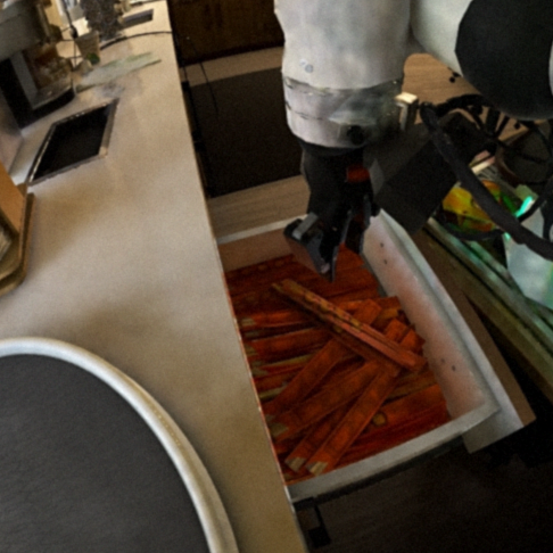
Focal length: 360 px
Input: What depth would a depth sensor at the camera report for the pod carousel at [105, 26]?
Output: 1227 millimetres
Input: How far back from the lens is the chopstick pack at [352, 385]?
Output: 400 millimetres
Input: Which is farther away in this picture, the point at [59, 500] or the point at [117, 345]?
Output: the point at [117, 345]
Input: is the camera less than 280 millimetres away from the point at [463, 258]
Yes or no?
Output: no
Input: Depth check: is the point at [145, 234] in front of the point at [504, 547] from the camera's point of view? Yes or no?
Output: yes
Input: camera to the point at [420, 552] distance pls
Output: 788 millimetres
